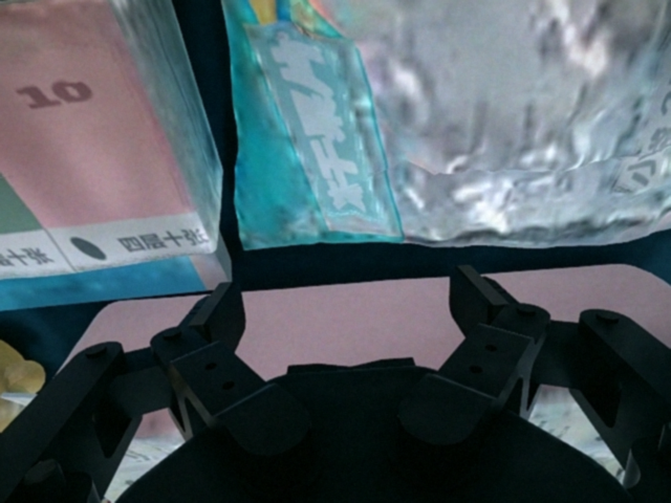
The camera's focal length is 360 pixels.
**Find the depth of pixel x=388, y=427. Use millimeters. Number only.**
68

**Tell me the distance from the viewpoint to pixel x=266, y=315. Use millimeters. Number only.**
179

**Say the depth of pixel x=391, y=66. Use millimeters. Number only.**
105

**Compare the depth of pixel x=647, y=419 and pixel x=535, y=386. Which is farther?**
pixel x=535, y=386

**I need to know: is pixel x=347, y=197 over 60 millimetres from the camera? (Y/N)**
Y

